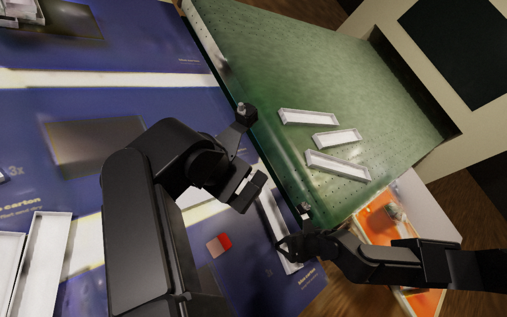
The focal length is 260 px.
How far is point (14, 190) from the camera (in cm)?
46.1
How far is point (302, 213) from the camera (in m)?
0.650
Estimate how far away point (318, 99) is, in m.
1.060
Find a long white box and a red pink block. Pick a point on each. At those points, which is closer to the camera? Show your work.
Long white box: at (34, 296), depth ≈ 40.9 cm
Red pink block: at (219, 247), depth ≈ 61.7 cm
Compare the depths: 40.9 < 61.7
Closer to the camera: long white box
